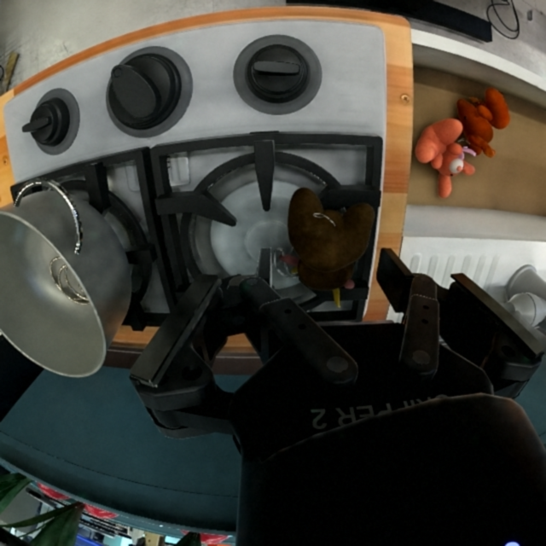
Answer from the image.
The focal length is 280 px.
Guess how far the orange brown plush toy seen at 474,122 is from the lens.
[A] 57 mm
[B] 195 mm
[C] 105 mm
B
Guess how far the dark brown plush toy seen at 338,246 is from the lens.
[A] 228 mm
[B] 132 mm
B
I want to know how far the pink plush toy seen at 442,144 is from the camera.
[A] 317 mm
[B] 218 mm
B
So how far is the orange brown plush toy seen at 474,122 from the dark brown plush toy seen at 338,246?
[A] 109 mm
[B] 220 mm
[C] 54 mm
[D] 443 mm
B
The pink plush toy seen at 442,144 to the stove knob seen at 146,84, how far?
[A] 1071 mm
[B] 254 mm
[C] 522 mm
[D] 124 mm
B
